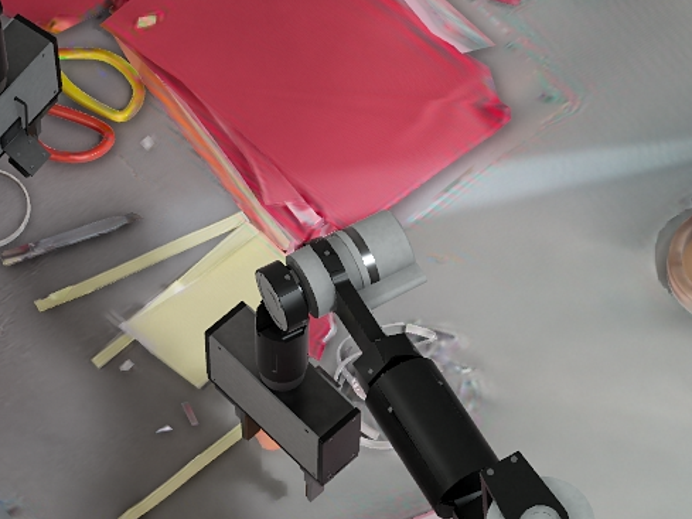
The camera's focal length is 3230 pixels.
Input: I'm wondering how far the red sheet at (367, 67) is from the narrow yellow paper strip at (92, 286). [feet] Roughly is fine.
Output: 1
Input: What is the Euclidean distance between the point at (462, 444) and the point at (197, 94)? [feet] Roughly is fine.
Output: 2
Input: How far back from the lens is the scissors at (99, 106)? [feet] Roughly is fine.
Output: 10
